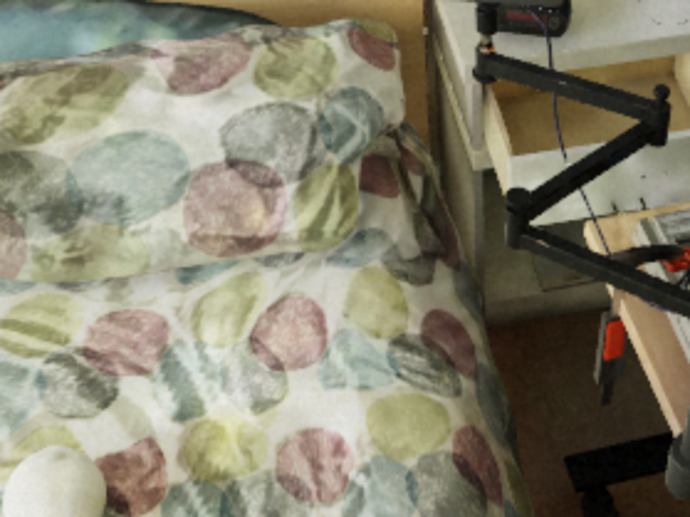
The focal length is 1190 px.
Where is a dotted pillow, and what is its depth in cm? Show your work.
Position in the image: (8, 189)
Opposite edges: (111, 47), (142, 274)
Size in the image = √((142 − 111)² + (274 − 47)²) = 229 px
Real size ≈ 35.4 cm
Depth = focal length × real size / size in the image = 1190 × 35.4 / 229 = 184.0 cm
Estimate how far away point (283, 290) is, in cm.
181.3
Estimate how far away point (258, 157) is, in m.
1.81
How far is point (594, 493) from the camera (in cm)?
196.8
